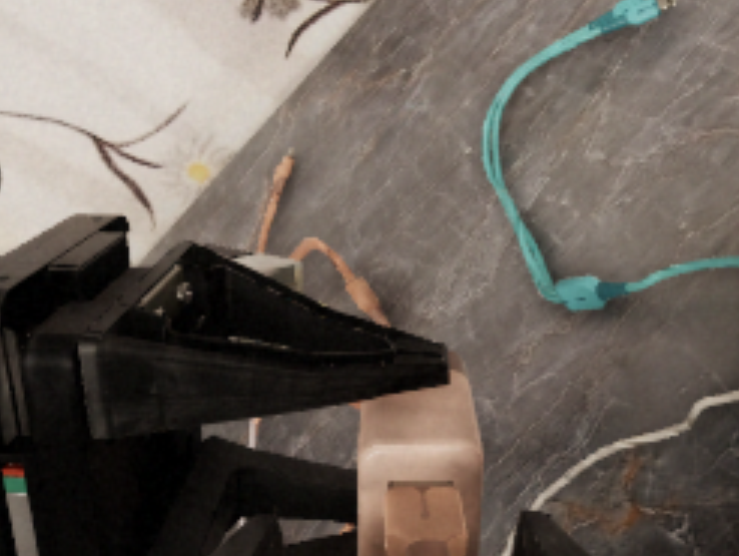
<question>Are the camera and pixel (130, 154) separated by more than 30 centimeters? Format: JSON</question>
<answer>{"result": true}</answer>
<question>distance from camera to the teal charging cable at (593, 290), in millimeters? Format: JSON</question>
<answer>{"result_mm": 305}</answer>
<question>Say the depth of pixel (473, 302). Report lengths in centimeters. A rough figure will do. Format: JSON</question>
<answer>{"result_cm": 37}</answer>
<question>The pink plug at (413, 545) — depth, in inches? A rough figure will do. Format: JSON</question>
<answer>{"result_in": 5}</answer>
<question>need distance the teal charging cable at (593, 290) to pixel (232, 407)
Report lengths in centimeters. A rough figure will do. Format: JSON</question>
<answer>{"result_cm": 19}</answer>
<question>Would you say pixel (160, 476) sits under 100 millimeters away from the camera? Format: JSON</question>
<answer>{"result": false}</answer>
